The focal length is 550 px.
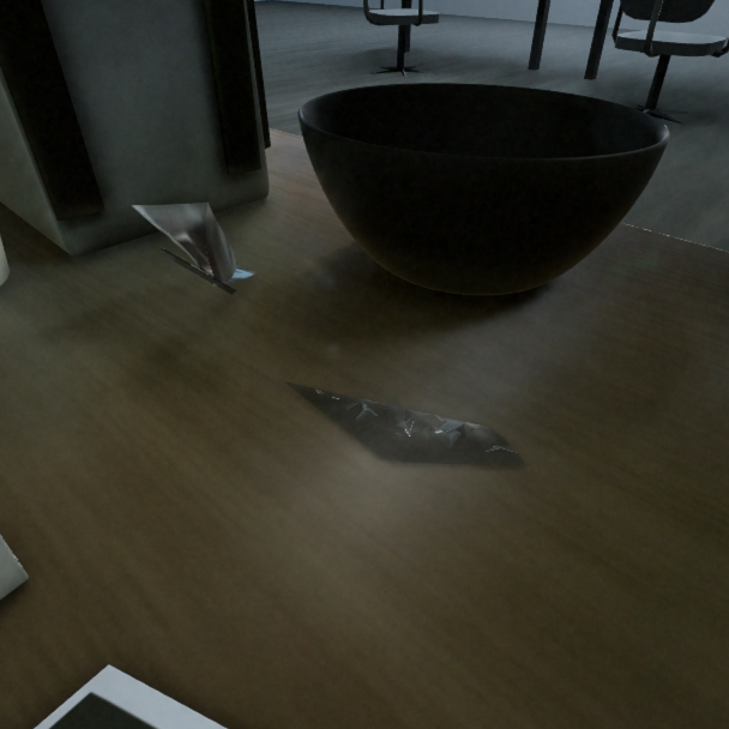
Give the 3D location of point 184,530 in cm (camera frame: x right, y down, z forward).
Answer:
(-5.2, 4.8, 15.6)

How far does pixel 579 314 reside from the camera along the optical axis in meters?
0.249

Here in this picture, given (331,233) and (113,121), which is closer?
(113,121)

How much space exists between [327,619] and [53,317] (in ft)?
0.631

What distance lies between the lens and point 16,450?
182 mm

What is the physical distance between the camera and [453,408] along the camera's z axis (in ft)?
0.649

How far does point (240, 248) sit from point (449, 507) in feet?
0.660

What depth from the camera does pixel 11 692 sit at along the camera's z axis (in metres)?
0.122

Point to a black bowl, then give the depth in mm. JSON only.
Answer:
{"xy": [459, 181], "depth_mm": 195}

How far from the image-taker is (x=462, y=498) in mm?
165

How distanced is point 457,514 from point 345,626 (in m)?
0.046

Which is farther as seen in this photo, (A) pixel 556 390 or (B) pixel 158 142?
(B) pixel 158 142

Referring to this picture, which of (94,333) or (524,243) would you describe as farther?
(94,333)

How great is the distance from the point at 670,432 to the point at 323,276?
17.1 cm

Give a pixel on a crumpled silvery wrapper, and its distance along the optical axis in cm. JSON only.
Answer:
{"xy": [209, 258], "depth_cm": 23.4}

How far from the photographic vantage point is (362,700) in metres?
0.120

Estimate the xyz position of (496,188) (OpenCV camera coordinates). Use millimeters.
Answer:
(47, -63, 195)

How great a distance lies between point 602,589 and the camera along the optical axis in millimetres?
141

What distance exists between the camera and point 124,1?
25.7cm
